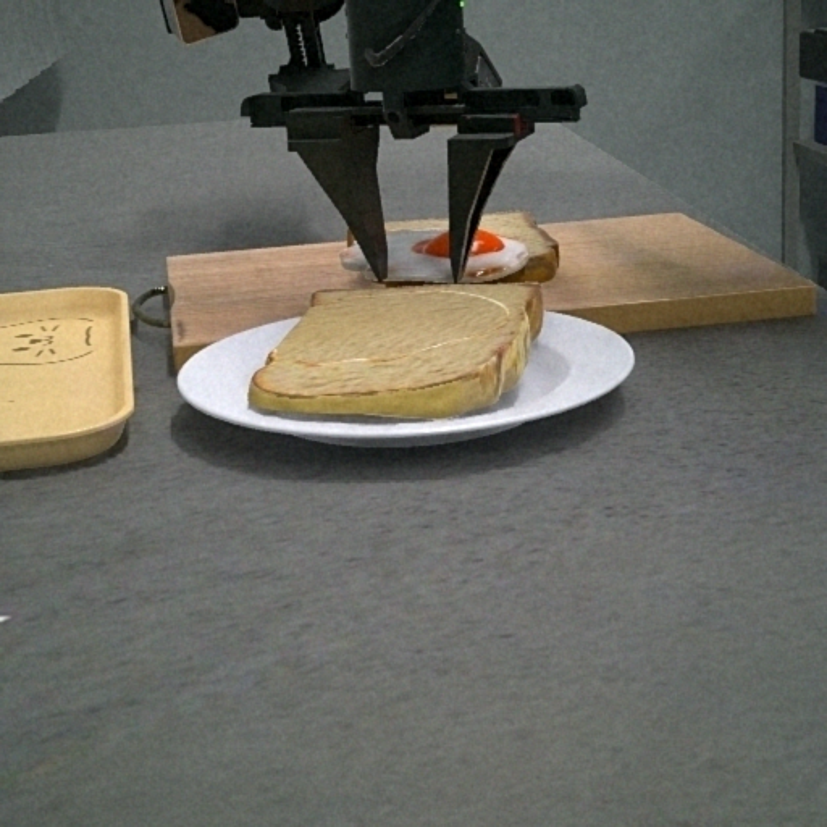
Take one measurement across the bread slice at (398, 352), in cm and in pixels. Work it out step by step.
Physical size ≈ 11.5 cm
Opposite edges: (268, 356), (529, 350)
Size in the image = √((529 - 268)² + (356 - 350)²) = 261 px
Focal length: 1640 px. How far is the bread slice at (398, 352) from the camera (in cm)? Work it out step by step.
Distance = focal length × physical size / size in the image = 1640 × 11.5 / 261 = 72.3 cm
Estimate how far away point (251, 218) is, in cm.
123.8
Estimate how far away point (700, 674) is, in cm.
47.0
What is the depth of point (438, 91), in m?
0.808
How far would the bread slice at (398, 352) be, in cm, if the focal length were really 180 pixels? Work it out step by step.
Distance = focal length × physical size / size in the image = 180 × 11.5 / 261 = 7.9 cm
